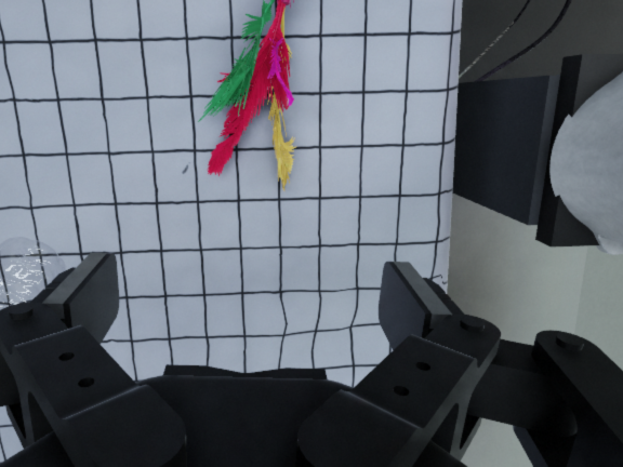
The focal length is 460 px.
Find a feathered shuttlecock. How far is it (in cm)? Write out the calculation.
Location: (261, 64)
Endpoints: (212, 98), (291, 94)
Size in pixels = sqrt((291 - 212)**2 + (98 - 94)**2) = 79 px
Real size ~ 6.2 cm
Distance from the camera = focal length * real size / size in pixels = 460 * 6.2 / 79 = 36.1 cm
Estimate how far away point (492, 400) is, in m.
0.10
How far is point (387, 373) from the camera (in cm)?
7.7
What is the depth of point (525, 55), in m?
0.89
